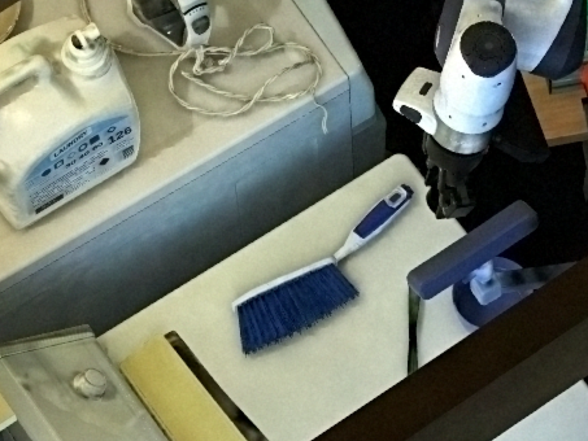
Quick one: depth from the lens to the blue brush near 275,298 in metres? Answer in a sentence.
Looking through the camera, the blue brush near 275,298 is about 4.56 m away.
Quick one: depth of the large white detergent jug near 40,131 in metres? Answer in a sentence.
Looking through the camera, the large white detergent jug near 40,131 is about 4.39 m away.
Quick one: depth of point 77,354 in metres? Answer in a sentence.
Looking through the camera, point 77,354 is about 4.48 m away.
